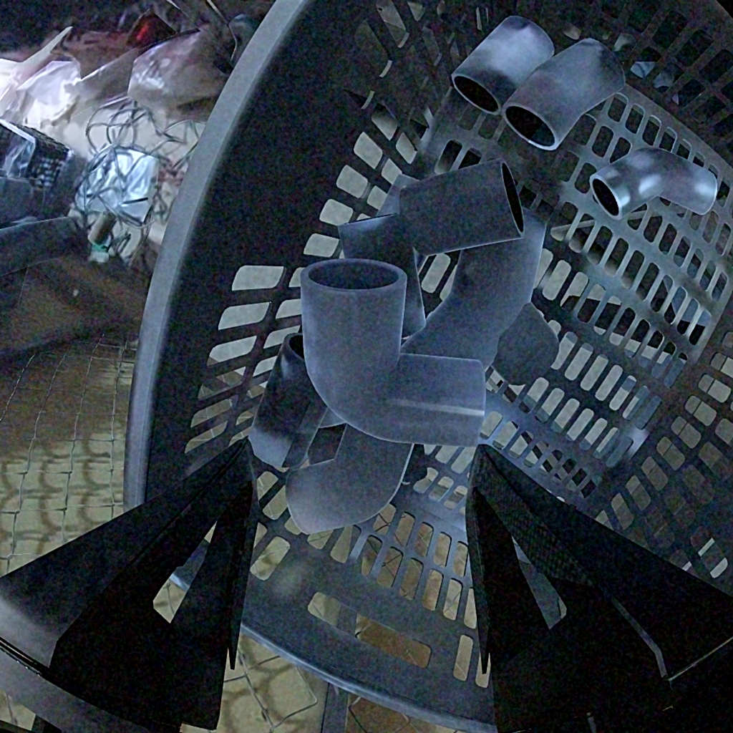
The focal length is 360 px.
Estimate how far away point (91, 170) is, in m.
0.773
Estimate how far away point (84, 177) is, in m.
0.779
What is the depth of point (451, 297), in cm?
20.1
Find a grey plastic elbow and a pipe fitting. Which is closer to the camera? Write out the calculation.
Grey plastic elbow: pixel (344, 369), depth ≈ 15.5 cm
Pipe fitting: pixel (350, 480), depth ≈ 20.6 cm
Compare the depths: 15.5 < 20.6
Answer: grey plastic elbow
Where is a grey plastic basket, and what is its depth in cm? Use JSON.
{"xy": [263, 106], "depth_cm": 9.2}
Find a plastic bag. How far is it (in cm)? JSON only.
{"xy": [162, 89], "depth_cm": 63.1}
